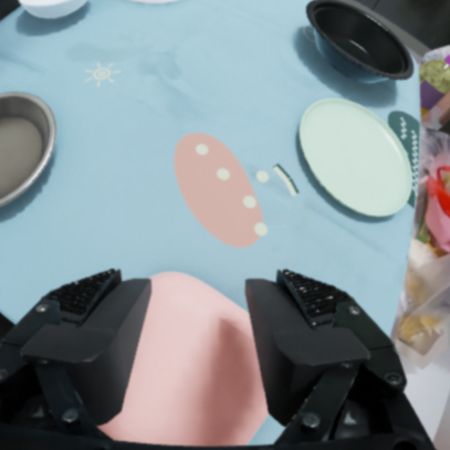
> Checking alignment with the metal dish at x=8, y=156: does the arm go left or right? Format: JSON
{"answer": "left"}
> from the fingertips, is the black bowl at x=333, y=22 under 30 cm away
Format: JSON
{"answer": false}
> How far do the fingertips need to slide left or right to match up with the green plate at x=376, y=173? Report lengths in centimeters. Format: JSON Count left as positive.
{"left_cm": -17.8}
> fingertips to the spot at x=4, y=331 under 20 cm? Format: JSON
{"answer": false}
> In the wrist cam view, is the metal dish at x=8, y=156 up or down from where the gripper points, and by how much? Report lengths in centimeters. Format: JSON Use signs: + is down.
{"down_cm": -7.1}
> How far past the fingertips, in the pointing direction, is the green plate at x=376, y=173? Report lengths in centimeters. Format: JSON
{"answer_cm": 13.6}
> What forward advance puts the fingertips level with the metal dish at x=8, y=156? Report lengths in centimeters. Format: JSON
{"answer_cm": 8.8}
